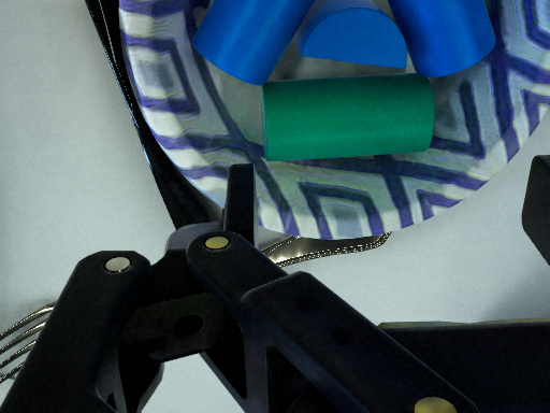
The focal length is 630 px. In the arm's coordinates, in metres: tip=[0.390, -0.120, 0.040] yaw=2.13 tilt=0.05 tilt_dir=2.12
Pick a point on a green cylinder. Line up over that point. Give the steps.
Green cylinder: at (376, 99)
Spot straight below the gripper: (352, 114)
Offset right in the image: about 0.009 m
Offset up in the image: about 0.004 m
Image right, in the arm's axes = (cos(yaw), sin(yaw)) = (cos(2.13), sin(2.13)) = (-0.531, 0.848)
Image up, in the arm's axes = (-sin(yaw), cos(yaw)) = (-0.848, -0.531)
Move = offset right * image right + offset up * image up = 0.009 * (-0.531, 0.848) + 0.004 * (-0.848, -0.531) = (-0.008, 0.006) m
Target = tip + move = (0.390, -0.120) + (-0.008, 0.006) = (0.382, -0.114) m
Length of the move = sqrt((-0.008)^2 + 0.006^2) = 0.010 m
Already lined up (within 0.02 m)? 0.010 < 0.02, so yes
